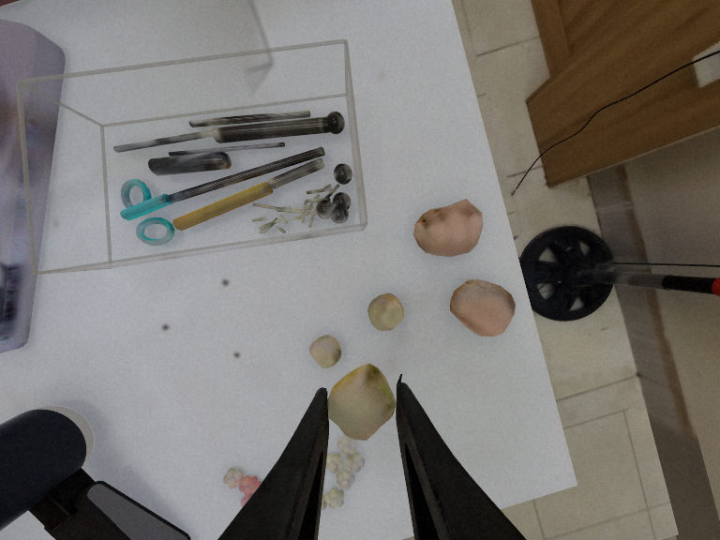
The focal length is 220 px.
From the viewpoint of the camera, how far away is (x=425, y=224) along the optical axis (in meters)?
0.129

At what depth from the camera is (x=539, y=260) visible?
82.5 cm

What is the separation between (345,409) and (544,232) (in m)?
1.056

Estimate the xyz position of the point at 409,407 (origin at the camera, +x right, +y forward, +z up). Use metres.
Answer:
(0.017, 0.075, -0.047)

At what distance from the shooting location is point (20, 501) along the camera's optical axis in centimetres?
11.5

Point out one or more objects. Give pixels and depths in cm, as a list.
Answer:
- clear tool organizer (77, 127): 12.8 cm
- small scissors (171, 199): 13.4 cm

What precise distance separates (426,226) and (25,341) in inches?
10.87

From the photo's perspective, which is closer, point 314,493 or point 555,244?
point 314,493

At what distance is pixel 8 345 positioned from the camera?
0.459 feet

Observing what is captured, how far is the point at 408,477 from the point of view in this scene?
7.2 cm

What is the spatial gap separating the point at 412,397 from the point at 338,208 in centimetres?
10.4

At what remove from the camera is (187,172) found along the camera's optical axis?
135 millimetres

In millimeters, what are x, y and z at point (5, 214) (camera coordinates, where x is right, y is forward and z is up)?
(-213, 131, 33)

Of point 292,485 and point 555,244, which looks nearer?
point 292,485

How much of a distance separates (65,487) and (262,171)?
0.748ft

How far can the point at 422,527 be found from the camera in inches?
2.56

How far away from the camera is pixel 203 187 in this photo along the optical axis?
0.135 m

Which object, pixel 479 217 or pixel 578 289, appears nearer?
pixel 479 217
